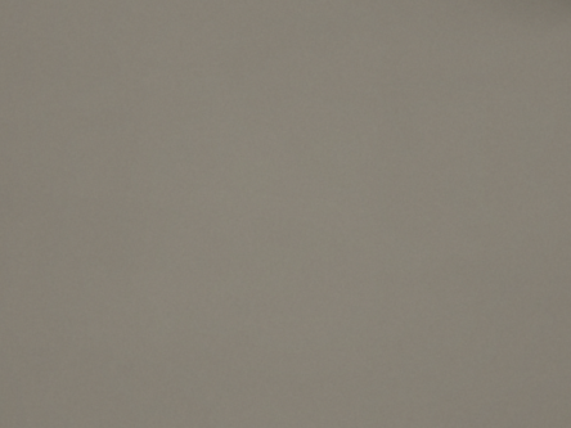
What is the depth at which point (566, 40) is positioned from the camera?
30.2 cm

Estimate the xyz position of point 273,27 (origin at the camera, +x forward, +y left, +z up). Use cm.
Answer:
(30.8, 0.2, 3.6)

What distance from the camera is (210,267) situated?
301mm

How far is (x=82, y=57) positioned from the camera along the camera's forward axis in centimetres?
31.0

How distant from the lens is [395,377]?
294 millimetres

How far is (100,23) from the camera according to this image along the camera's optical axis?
1.020ft

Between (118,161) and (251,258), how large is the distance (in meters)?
0.032

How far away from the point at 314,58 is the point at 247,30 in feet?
0.046

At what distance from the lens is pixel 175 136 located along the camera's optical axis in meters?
0.306

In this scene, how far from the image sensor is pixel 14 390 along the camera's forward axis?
0.986 ft

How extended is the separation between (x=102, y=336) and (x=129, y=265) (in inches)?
0.55

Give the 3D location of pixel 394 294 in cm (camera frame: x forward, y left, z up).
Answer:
(29.7, -2.0, -1.5)

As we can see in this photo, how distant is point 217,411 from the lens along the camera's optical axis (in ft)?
0.972

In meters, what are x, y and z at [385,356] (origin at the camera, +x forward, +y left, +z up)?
(0.295, -0.018, -0.026)

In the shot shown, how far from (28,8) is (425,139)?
0.266 feet

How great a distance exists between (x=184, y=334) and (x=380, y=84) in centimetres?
6.0

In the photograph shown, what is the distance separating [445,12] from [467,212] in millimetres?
39

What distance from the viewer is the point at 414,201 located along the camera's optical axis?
0.299 m
